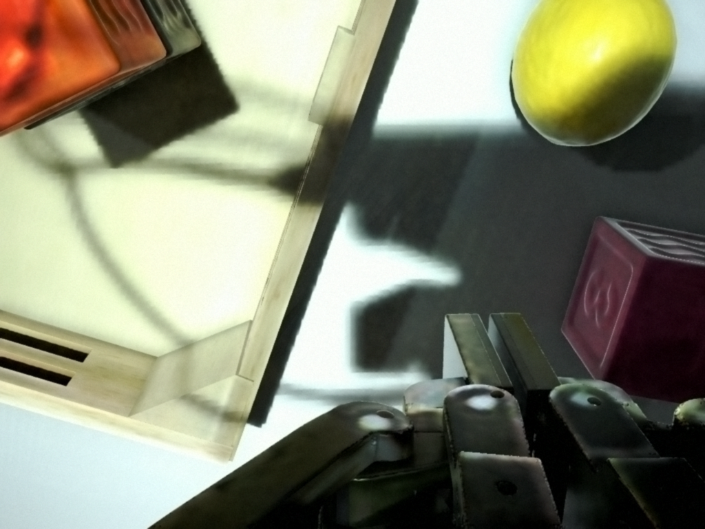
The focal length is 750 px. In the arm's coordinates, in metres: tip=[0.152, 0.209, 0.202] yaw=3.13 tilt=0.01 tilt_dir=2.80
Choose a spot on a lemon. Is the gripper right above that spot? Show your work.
Lemon: pixel (580, 62)
Spot straight below the gripper: (417, 197)
Error right in the image ~ 0.044 m
Error up in the image ~ 0.057 m
Image right, in the arm's axes = (cos(yaw), sin(yaw)) = (cos(3.13), sin(3.13)) = (-1.000, 0.012)
Image up, in the arm's axes = (-sin(yaw), cos(yaw)) = (-0.012, -1.000)
Move = error right * image right + error up * image up = 0.044 * (-1.000, 0.012) + 0.057 * (-0.012, -1.000) = (-0.045, -0.056) m
Goal = tip + move = (0.152, 0.209) + (-0.045, -0.056) = (0.107, 0.153) m
Length of the move = sqrt((-0.045)**2 + (-0.056)**2) = 0.072 m
Lined up (within 0.02 m)? 0.072 >= 0.02, so no
